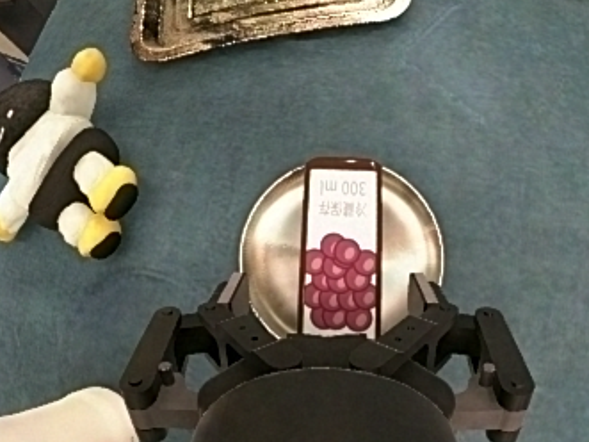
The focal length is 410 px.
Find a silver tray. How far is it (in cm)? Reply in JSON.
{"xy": [185, 16], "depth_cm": 33.6}
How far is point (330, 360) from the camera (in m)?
0.133
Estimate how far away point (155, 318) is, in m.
0.154
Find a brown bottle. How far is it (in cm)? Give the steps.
Position in the image: (344, 209)
Opposite edges: (300, 245), (382, 248)
Size in pixels = √((382 − 300)² + (248 − 245)²) = 82 px
Real size ≈ 4.7 cm
Depth = focal length × real size ÷ size in pixels = 410 × 4.7 ÷ 82 = 23.5 cm
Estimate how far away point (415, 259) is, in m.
0.281
